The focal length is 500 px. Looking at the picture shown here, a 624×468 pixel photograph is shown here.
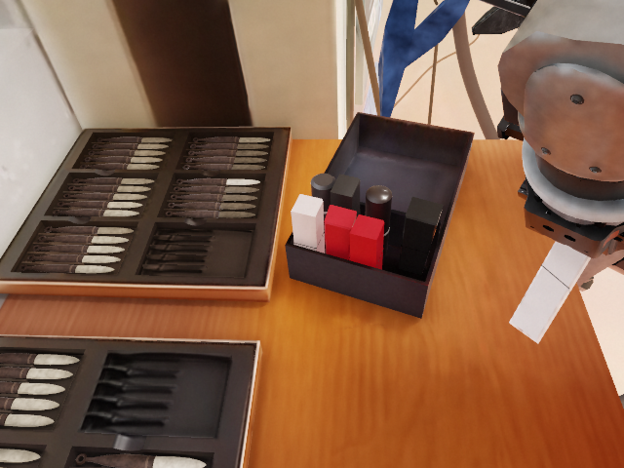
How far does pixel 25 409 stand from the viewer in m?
0.358

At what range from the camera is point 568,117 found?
15.0cm

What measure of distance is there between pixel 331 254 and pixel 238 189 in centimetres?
14.5

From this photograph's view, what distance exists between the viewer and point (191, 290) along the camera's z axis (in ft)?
1.377

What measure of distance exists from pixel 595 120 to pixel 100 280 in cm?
39.0

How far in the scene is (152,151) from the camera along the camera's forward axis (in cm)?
55.0

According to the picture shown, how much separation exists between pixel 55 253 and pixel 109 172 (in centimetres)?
11.1

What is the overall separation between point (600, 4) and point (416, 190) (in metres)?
0.377

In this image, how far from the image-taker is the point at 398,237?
1.467ft

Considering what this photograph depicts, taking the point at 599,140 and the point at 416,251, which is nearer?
the point at 599,140

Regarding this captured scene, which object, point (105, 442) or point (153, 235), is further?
point (153, 235)

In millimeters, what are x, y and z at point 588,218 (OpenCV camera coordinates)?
(112, -6, 204)

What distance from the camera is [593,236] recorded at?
213 mm

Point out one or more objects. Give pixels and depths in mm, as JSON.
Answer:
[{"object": "square white lipstick tube", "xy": [550, 280], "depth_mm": 298}, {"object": "knife", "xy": [19, 371], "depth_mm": 376}, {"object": "large black tool case", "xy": [155, 409], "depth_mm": 356}]

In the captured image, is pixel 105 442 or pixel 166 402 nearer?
pixel 105 442

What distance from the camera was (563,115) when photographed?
151mm

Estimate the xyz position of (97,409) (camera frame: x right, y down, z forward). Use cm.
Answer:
(-15.3, 12.6, 35.8)

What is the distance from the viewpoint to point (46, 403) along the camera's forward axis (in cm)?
35.9
